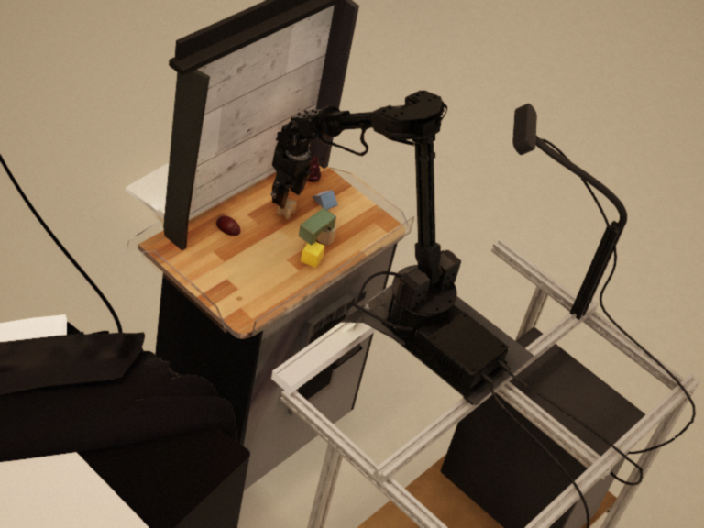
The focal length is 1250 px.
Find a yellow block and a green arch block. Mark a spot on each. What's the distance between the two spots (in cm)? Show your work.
Yellow block: pixel (313, 257), depth ~ 207.4 cm
Green arch block: pixel (317, 225), depth ~ 207.7 cm
Offset in the image plane ~ 5.4 cm
Depth offset = 207.7 - 207.4 = 0.3 cm
Distance = sqrt(offset in the image plane**2 + depth offset**2) = sqrt(5.4**2 + 0.3**2) = 5.4 cm
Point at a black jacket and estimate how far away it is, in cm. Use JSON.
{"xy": [125, 379], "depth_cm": 189.8}
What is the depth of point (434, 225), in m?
1.874
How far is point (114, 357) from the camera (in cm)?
190.1
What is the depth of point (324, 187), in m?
2.229
